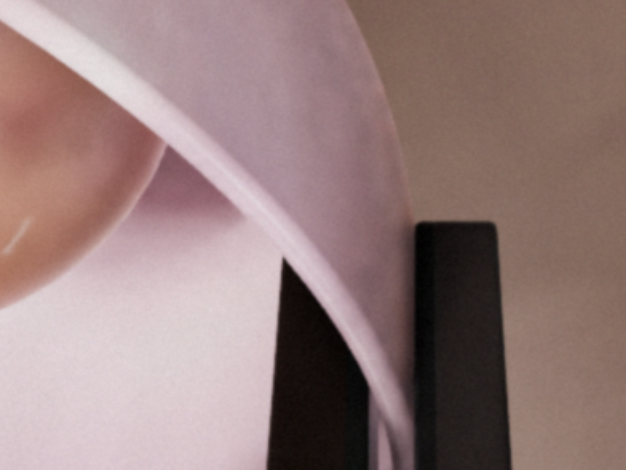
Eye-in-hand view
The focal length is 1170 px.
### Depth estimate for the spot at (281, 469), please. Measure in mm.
~80 mm

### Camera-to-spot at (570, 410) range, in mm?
~308 mm

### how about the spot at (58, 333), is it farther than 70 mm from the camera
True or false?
True

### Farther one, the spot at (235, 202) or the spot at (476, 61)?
The spot at (476, 61)

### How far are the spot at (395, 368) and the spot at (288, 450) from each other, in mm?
~9 mm

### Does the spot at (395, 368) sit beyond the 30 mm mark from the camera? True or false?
True

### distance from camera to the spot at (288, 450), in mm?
~81 mm

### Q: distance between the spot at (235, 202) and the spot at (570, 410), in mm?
~253 mm

